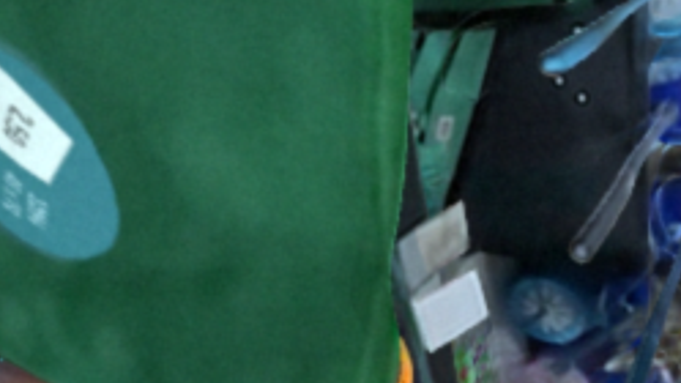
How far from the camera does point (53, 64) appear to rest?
0.644 ft

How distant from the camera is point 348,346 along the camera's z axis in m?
0.189

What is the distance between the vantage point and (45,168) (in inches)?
8.46

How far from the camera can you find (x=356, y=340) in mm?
187

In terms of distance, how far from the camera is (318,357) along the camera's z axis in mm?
197

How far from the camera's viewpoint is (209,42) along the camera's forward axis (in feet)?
0.552

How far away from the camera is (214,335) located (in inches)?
8.43

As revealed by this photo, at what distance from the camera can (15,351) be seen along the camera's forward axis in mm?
286

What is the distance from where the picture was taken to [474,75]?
0.665m
